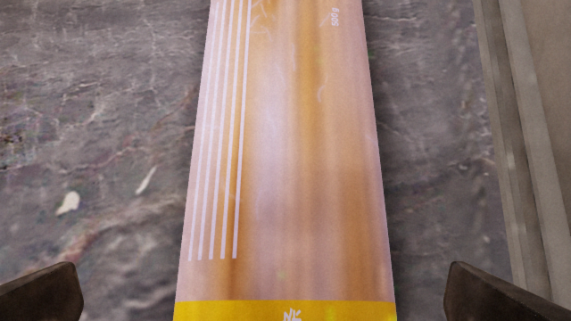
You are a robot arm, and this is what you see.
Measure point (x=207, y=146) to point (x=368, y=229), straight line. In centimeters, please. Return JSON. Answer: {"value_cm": 7.0}
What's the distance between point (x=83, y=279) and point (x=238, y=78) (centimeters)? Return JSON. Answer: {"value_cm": 10.3}
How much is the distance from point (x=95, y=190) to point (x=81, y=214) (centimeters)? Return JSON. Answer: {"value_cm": 1.2}
